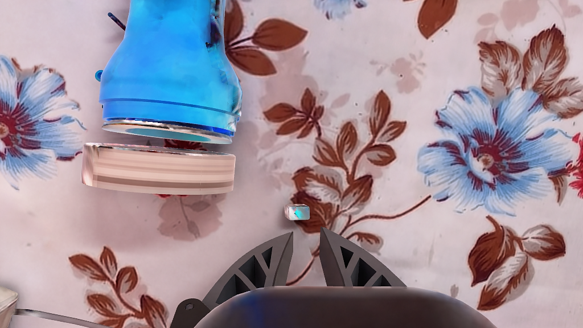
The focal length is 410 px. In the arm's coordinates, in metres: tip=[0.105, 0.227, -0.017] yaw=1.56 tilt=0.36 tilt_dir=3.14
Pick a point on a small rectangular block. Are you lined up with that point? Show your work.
Small rectangular block: at (292, 209)
Where the gripper would land: (304, 227)
Gap right in the picture ~ -0.006 m
Gap up in the picture ~ 0.011 m
Picture right, in the arm's axes = (cos(yaw), sin(yaw)) = (cos(1.56), sin(1.56)) = (0.011, 1.000)
Picture up, in the arm's axes = (-sin(yaw), cos(yaw)) = (-1.000, 0.011)
Move = gap right * picture right + gap up * picture up = -0.006 * (0.011, 1.000) + 0.011 * (-1.000, 0.011) = (-0.011, -0.006) m
Target = tip + move = (0.105, 0.227) + (-0.011, -0.006) = (0.094, 0.221) m
Length of the move = sqrt((-0.011)**2 + (-0.006)**2) = 0.013 m
Lined up (within 0.02 m)? 0.013 < 0.02, so yes
